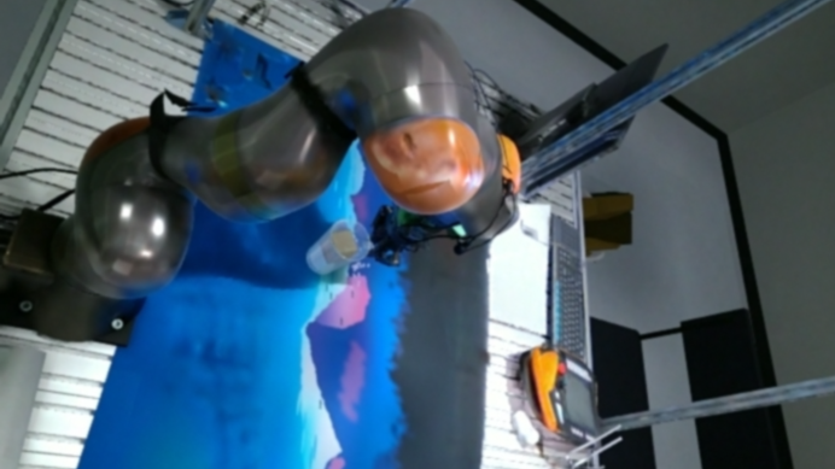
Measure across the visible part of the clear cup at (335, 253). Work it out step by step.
True size ≈ 14.0 cm
Endpoints: (317, 272), (363, 226)
Size in the image = sqrt((363 - 317)^2 + (272 - 226)^2) = 65 px
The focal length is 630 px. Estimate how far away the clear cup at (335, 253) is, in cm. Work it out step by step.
Distance = focal length * true size / size in the image = 630 * 14.0 / 65 = 135.7 cm
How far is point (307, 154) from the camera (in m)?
0.697
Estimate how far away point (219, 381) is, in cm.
114.9
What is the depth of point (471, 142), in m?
0.664
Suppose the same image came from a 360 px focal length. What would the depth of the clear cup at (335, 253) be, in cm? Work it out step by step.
Distance = focal length * true size / size in the image = 360 * 14.0 / 65 = 77.5 cm
